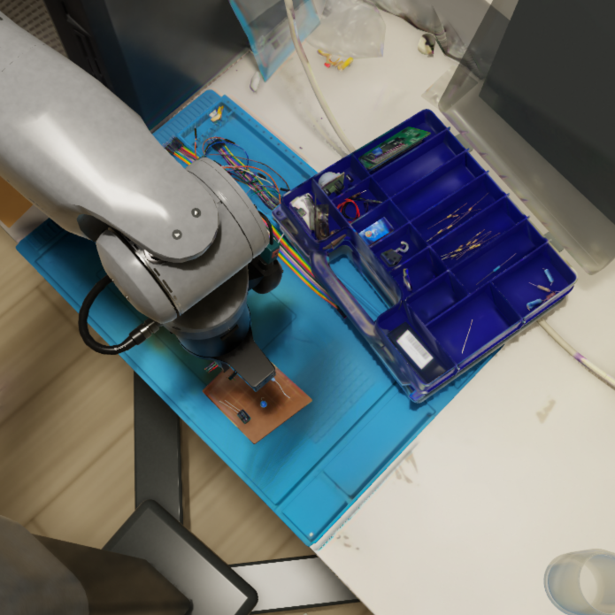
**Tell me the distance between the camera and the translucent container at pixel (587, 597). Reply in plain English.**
Close to 69.0 centimeters.

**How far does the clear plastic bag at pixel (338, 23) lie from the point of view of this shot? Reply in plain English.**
Its depth is about 91.6 centimeters.

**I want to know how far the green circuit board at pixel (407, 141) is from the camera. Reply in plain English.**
Around 79.1 centimeters.

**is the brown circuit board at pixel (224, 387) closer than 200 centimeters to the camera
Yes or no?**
Yes

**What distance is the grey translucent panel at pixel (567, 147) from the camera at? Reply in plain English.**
That's 73.8 centimeters.

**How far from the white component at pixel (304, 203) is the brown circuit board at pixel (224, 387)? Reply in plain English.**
20.8 centimeters

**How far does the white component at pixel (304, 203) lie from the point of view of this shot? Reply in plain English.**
78.0 centimeters from the camera.

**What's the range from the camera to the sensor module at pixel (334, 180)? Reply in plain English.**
It's 77.3 centimeters away.

